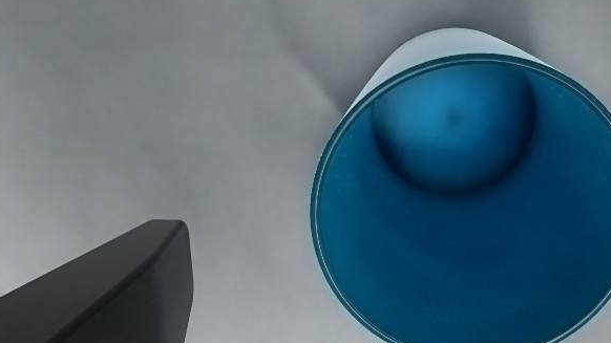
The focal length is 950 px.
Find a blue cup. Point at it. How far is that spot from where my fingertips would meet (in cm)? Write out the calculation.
Where the fingertips would meet: pixel (481, 268), depth ~ 11.1 cm
Blue cup: pixel (512, 187), depth ~ 16.3 cm
Ahead = object depth - fingertip depth = 16.3 - 11.1 = 5.2 cm
Right of the fingertips ~ 1.2 cm
Down from the fingertips ~ -1.0 cm
Straight-line distance = sqrt(ahead**2 + right**2 + down**2) = sqrt(5.2**2 + 1.2**2 + (-1.0)**2) = 5.4 cm
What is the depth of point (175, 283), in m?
0.104
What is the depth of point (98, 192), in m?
0.175
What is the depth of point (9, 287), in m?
0.183
